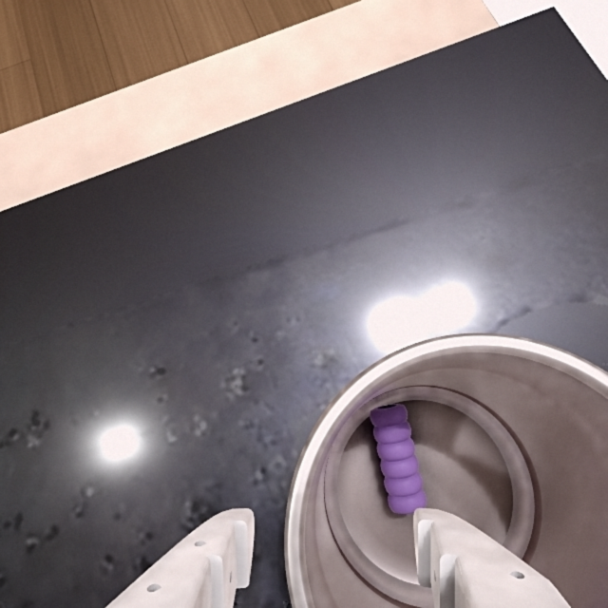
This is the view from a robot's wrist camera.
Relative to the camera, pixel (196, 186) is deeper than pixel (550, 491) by 3.3 inches.
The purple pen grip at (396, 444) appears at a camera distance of 6.2 inches.
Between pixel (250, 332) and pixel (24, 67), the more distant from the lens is pixel (24, 67).
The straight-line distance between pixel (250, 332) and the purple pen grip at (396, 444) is 3.4 inches.
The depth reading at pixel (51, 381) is 8.1 inches.
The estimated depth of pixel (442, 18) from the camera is 9.7 inches.
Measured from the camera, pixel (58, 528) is 7.4 inches away.
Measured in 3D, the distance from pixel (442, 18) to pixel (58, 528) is 13.0 inches.
